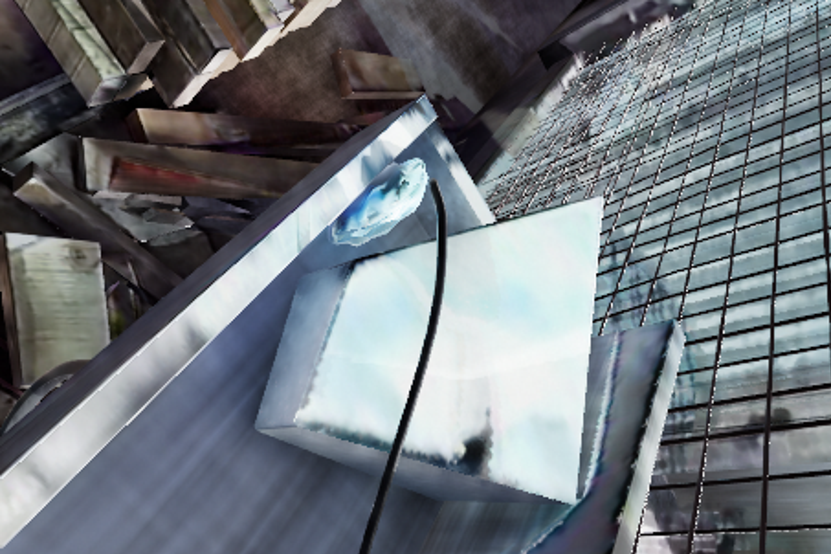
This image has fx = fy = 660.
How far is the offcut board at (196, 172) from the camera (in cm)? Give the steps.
True span ≈ 5.1 cm
Opposite edges: (195, 196), (198, 150)
Apparent span = √((198 - 195)² + (196 - 150)²) = 46 px
Distance = focal length × true span / apparent span = 660 × 5.1 / 46 = 73.2 cm
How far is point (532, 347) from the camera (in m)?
0.29
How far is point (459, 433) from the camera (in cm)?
26.3
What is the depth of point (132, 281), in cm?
67.5
